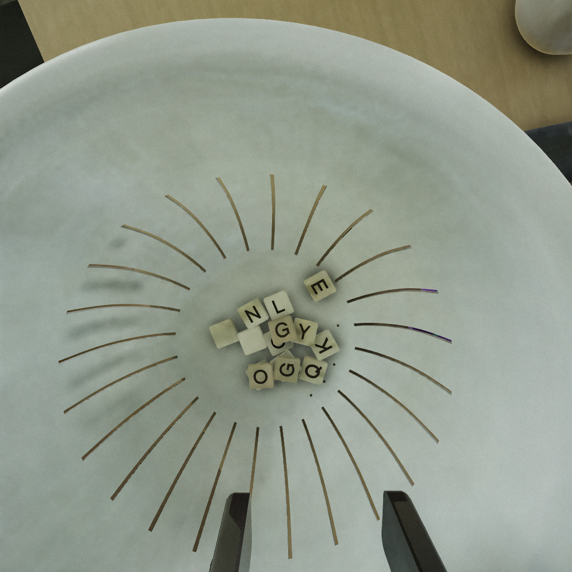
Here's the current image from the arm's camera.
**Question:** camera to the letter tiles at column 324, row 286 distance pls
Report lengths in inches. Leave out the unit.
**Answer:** 8.6

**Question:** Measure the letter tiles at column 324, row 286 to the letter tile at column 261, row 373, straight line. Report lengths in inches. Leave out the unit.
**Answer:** 3.3

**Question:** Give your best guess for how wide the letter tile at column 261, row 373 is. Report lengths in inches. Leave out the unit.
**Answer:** 0.7

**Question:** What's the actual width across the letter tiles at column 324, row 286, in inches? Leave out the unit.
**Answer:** 0.8

